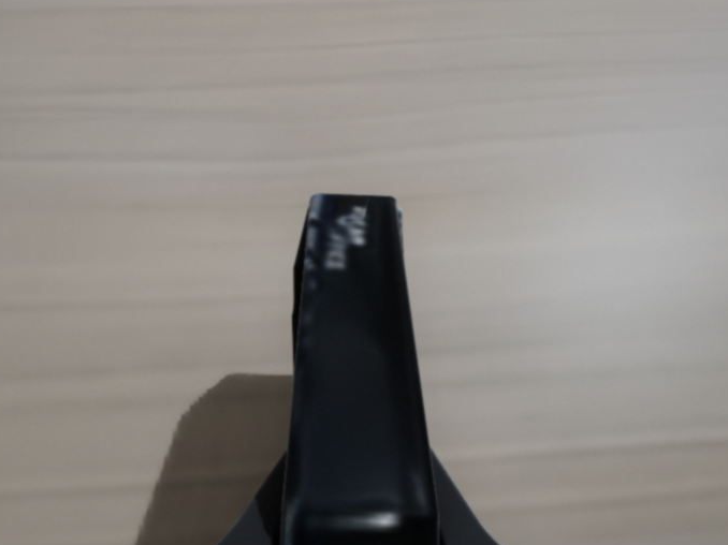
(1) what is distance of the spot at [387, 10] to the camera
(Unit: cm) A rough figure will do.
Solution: The camera is 31 cm from the spot at [387, 10].
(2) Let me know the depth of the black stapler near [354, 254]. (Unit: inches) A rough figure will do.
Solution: Looks like 5 in.
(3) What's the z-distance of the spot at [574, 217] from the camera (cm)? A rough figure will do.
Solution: Close to 24 cm.
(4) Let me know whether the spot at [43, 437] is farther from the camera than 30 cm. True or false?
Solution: False.
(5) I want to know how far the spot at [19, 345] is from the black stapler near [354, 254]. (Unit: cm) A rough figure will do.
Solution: ~16 cm
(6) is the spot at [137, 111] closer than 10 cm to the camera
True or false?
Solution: False.
